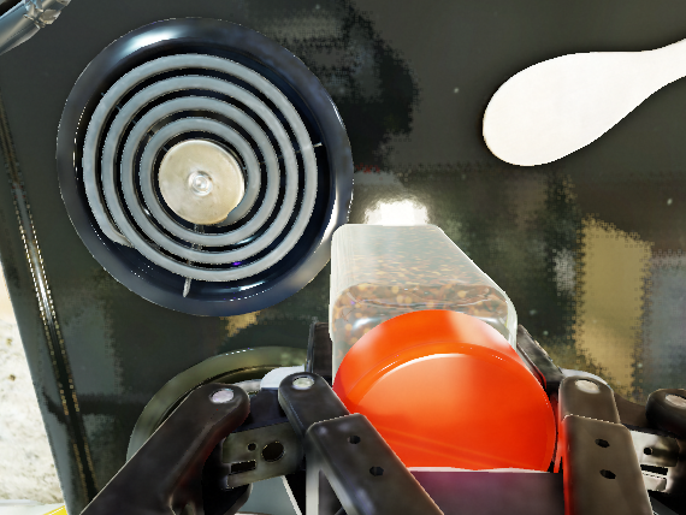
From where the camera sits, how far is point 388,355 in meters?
0.115

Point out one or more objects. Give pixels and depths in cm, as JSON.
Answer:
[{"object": "stove burner coil", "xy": [223, 197], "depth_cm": 30.6}, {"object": "wooden spoon", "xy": [554, 108], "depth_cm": 29.5}]

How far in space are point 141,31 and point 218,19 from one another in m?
0.046

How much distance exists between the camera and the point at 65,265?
1.080 ft

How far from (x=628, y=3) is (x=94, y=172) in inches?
13.22

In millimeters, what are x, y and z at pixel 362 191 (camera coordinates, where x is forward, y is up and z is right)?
(315, 42, 13)

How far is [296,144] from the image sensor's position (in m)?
0.336

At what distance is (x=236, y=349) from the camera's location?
1.135 feet

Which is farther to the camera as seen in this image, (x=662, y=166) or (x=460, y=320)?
(x=662, y=166)

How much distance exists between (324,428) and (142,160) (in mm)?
257

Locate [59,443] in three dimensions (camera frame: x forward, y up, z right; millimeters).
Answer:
(361, -139, -212)

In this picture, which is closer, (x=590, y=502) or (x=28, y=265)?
(x=590, y=502)

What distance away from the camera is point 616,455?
87mm

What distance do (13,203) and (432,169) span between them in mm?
270

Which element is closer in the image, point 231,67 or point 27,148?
point 231,67

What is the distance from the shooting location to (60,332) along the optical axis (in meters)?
0.343

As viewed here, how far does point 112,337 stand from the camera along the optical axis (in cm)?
34.4

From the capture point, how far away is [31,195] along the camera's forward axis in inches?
12.46
